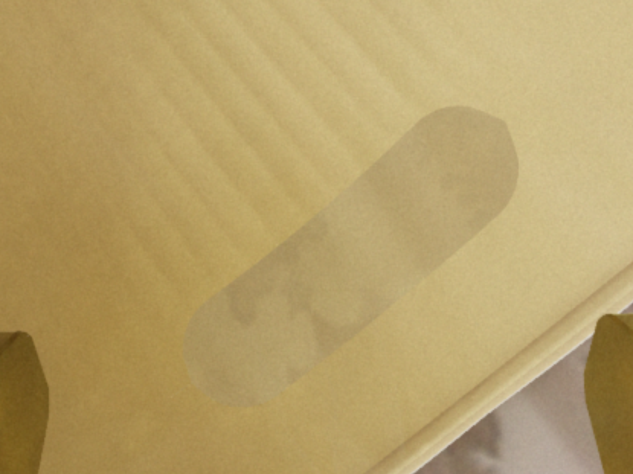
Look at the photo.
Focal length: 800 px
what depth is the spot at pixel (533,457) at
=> 19.0 cm.
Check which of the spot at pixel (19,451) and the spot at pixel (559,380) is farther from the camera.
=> The spot at pixel (559,380).
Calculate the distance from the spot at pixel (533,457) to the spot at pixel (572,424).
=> 1.4 cm.
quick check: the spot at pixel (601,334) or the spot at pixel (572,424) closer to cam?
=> The spot at pixel (601,334).
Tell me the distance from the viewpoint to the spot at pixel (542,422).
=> 18.7 cm.
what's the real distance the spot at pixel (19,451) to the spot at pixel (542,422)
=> 13.2 cm.
